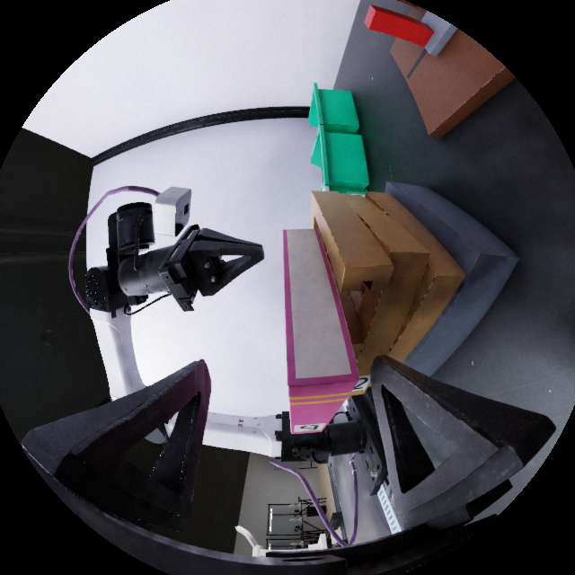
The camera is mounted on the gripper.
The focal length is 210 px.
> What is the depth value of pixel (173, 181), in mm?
The depth is 539 millimetres.
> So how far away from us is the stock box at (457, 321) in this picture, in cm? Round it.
Roughly 11 centimetres.
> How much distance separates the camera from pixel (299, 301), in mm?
Somewhere near 97 millimetres.
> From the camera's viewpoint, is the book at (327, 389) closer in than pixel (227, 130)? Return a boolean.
True
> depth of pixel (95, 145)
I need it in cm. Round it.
Estimated at 42 centimetres.
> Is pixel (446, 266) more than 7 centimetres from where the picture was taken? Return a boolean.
True
